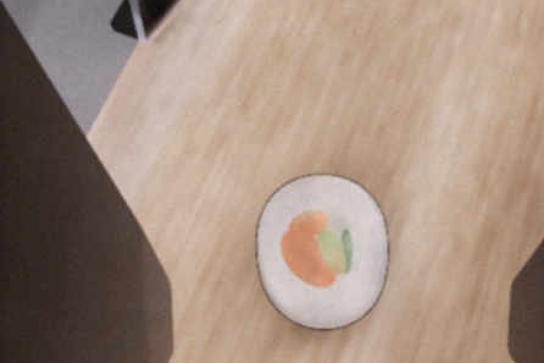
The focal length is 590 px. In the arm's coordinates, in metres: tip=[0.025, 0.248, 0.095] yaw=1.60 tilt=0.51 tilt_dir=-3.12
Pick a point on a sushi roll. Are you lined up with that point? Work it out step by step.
Sushi roll: at (332, 269)
Where the gripper would land: (326, 346)
Offset right in the image ≈ 0.000 m
Offset up in the image ≈ 0.015 m
Image right, in the arm's axes = (cos(yaw), sin(yaw)) = (cos(1.60), sin(1.60)) = (-0.029, 1.000)
Image up, in the arm's axes = (-sin(yaw), cos(yaw)) = (-1.000, -0.029)
Move = offset right × image right + offset up × image up = 0.000 × (-0.029, 1.000) + 0.015 × (-1.000, -0.029) = (-0.015, 0.000) m
New position = tip + move = (0.025, 0.248) + (-0.015, 0.000) = (0.010, 0.248) m
Length of the move = √((-0.015)² + 0.000²) = 0.015 m
Lined up (within 0.02 m)? 0.015 < 0.02, so yes
